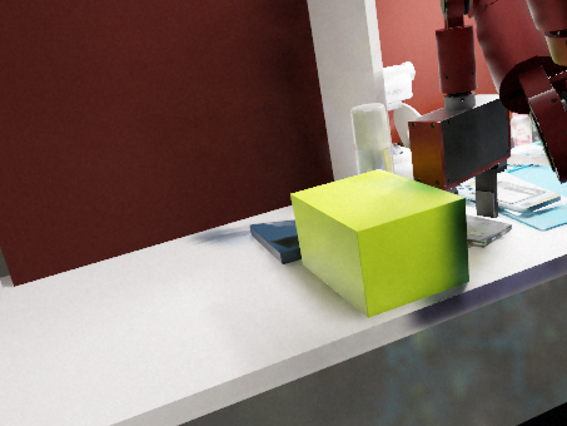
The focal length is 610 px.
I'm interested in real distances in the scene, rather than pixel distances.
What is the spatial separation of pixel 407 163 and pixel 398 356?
545mm

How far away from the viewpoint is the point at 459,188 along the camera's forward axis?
35.69 inches

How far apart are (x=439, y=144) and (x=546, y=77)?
17.4 centimetres

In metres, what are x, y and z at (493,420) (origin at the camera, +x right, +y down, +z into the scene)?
(0.511, 0.503, 1.461)

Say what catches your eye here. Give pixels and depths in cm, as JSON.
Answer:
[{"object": "green carton", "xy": [368, 219], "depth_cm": 61.6}, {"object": "grey rectangular block", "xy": [488, 227], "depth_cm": 76.8}]

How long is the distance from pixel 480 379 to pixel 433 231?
3.025ft

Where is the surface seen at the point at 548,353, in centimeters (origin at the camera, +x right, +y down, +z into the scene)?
(65.3, 34.6, 147.6)

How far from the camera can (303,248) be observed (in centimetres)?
75.8

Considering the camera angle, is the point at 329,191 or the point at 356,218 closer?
the point at 356,218

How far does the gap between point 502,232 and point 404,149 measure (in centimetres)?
25.9

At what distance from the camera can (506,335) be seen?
140.8 centimetres

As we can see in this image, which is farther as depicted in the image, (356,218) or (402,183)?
(402,183)

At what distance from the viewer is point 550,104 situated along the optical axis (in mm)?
477

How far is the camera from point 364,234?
1.956ft

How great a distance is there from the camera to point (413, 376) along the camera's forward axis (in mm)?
1336

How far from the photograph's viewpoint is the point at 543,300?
4.676 ft

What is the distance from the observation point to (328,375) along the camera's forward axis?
1.25 m

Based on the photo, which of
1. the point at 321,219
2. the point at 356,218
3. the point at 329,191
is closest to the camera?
the point at 356,218
